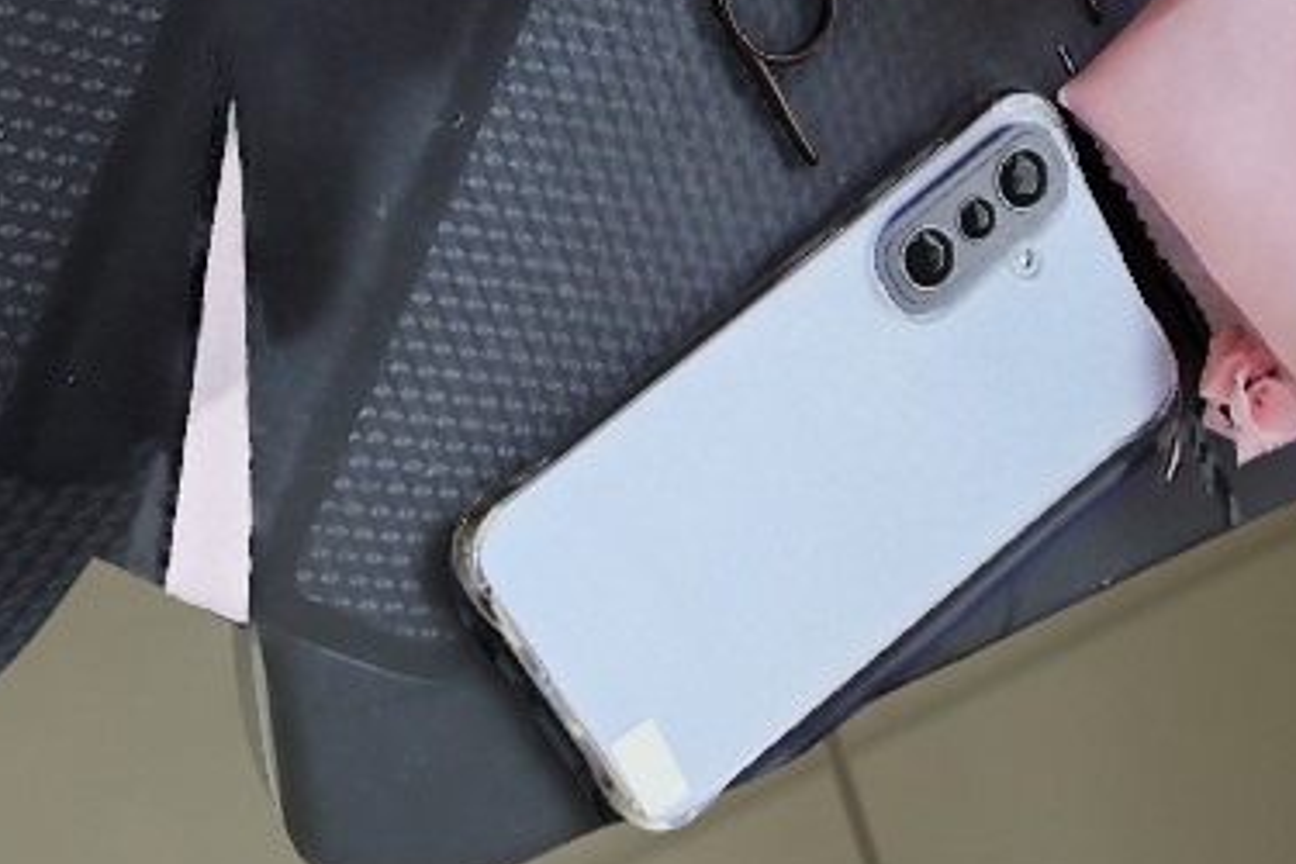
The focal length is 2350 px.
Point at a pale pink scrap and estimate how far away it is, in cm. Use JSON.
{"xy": [212, 444], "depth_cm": 47.9}
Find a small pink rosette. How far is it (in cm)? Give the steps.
Pixel: (1232, 361)
Edge pixels: (1206, 364), (1293, 442)
Size in pixels = sqrt((1293 - 1206)^2 + (442 - 364)^2) = 117 px
Real size ≈ 2.8 cm
Distance from the camera = focal length * real size / size in pixels = 2350 * 2.8 / 117 = 56.2 cm
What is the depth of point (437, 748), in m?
0.52
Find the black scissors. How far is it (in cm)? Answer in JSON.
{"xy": [782, 60], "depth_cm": 50.8}
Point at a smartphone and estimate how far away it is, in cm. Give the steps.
Pixel: (654, 537)
Edge pixels: (543, 692), (1112, 236)
Size in pixels = sqrt((1112 - 543)^2 + (692 - 236)^2) = 729 px
Real size ≈ 17.0 cm
Distance from the camera = focal length * real size / size in pixels = 2350 * 17.0 / 729 = 54.8 cm
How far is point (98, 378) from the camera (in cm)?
46.8
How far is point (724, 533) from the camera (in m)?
0.53
